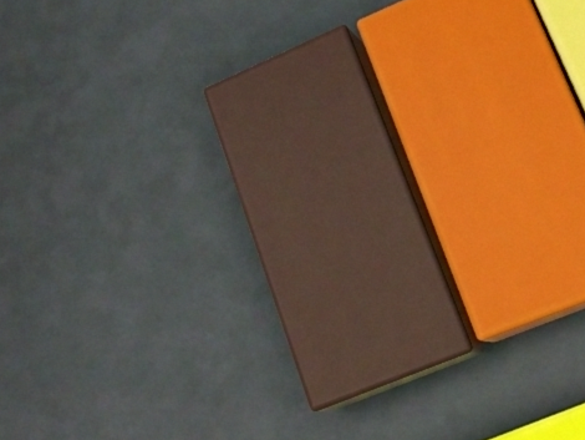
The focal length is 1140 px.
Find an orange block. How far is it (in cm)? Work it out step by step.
Position in the image: (488, 168)
Edge pixels: (419, 189), (581, 117)
Size in pixels = sqrt((581 - 419)^2 + (189 - 117)^2) = 177 px
Physical size ≈ 2.8 cm
Distance from the camera = focal length * physical size / size in pixels = 1140 * 2.8 / 177 = 18.0 cm
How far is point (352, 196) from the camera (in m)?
0.190
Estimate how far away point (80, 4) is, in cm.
23.2
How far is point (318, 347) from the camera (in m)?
0.186
